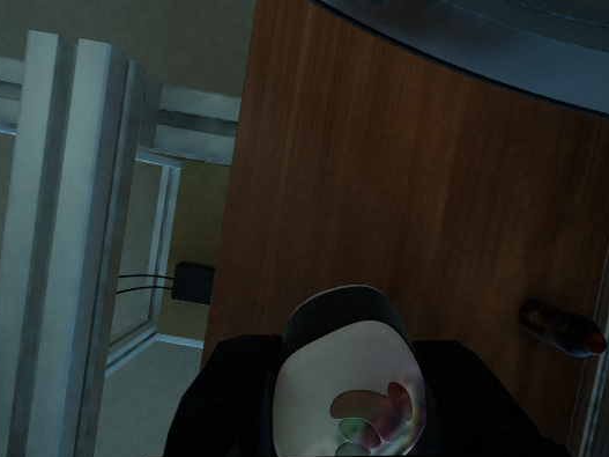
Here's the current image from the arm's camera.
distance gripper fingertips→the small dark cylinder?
117 mm
